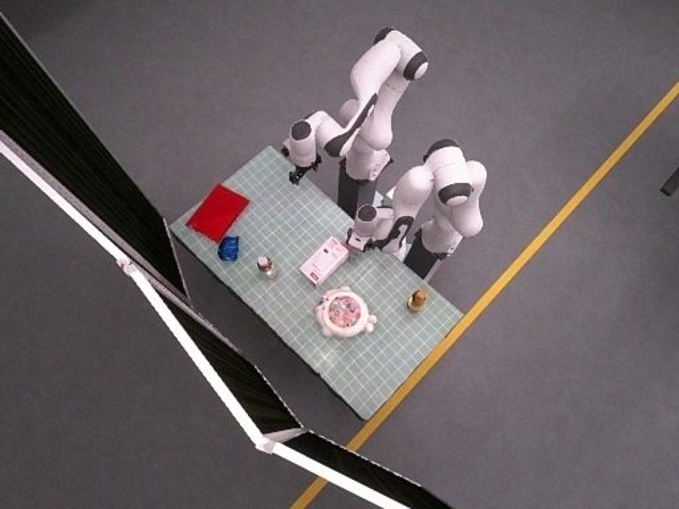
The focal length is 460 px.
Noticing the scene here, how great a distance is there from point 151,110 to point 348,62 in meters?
1.385

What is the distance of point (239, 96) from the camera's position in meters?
3.164

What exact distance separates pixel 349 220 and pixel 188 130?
5.067ft

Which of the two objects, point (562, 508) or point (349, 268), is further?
point (562, 508)

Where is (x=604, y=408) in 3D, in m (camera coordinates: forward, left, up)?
(2.530, -1.441, -0.842)

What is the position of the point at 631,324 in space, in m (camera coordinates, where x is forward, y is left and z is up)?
(2.696, -1.697, -0.404)

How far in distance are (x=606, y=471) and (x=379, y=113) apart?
2177mm

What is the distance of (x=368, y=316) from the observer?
1.940 metres

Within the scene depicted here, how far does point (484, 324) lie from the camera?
8.767ft

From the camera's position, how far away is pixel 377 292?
201.5 centimetres

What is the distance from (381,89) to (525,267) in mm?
1577

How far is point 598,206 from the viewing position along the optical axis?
9.683ft

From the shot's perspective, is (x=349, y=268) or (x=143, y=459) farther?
(x=143, y=459)

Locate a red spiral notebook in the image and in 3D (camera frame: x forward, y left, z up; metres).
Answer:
(220, 216), at (2.107, 0.539, 0.171)

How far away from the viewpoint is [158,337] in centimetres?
259.6

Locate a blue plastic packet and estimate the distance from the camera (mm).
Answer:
[227,253], 2031 mm

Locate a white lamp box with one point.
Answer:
(318, 268)

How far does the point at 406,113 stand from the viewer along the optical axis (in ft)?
10.343

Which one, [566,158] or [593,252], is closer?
[593,252]

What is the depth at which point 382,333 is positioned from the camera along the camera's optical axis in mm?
1955
